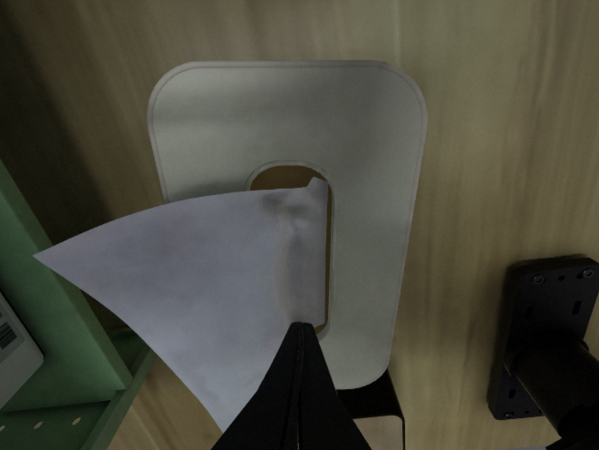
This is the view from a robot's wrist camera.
Query: Camera-to-box lid at pixel (x=371, y=187) range?
[A] 0.12 m
[B] 0.06 m
Result: A
Query: How far away from the viewer does the tissue box at pixel (x=391, y=66) sit?
[A] 0.10 m
[B] 0.16 m
Result: A
Query: How far is the box lid at pixel (x=371, y=187) away from the tissue box at pixel (x=391, y=66)?
[A] 0.09 m
[B] 0.05 m
Result: B
Query: depth of the spot at (x=186, y=191)
[A] 0.17 m
[B] 0.12 m
[C] 0.09 m
[D] 0.06 m
Result: B
